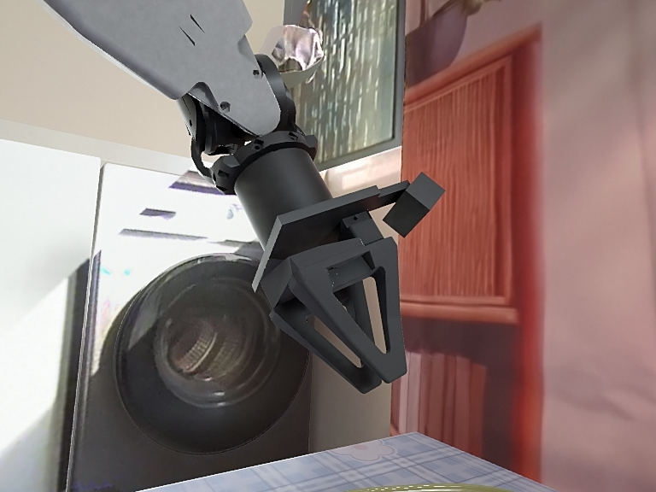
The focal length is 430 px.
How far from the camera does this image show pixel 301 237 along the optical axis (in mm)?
256

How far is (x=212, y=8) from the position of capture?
24.3 centimetres

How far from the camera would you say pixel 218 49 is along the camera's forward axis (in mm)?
253

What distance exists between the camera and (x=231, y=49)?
257mm

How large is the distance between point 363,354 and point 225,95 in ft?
0.57

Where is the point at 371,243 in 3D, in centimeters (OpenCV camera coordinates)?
(2.6, -0.2, 25.9)

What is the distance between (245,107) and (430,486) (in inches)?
9.69

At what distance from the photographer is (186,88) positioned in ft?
0.83

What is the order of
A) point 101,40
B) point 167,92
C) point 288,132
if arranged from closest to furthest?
point 101,40
point 167,92
point 288,132

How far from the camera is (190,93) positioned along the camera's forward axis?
10.23 inches

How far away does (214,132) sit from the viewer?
289 millimetres

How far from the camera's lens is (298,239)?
0.843 ft

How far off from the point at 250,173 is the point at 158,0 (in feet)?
0.34

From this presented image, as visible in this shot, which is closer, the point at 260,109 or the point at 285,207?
the point at 285,207

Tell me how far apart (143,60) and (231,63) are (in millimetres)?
50

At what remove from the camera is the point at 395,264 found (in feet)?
0.84

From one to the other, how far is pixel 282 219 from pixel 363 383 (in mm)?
116

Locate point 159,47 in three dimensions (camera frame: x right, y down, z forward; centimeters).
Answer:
(-9.2, -10.8, 23.7)

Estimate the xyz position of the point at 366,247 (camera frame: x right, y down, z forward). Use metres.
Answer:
(0.022, 0.001, 0.250)

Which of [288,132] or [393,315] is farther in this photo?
[288,132]

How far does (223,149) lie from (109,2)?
12.1 centimetres

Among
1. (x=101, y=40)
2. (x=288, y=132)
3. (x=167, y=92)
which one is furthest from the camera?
(x=288, y=132)
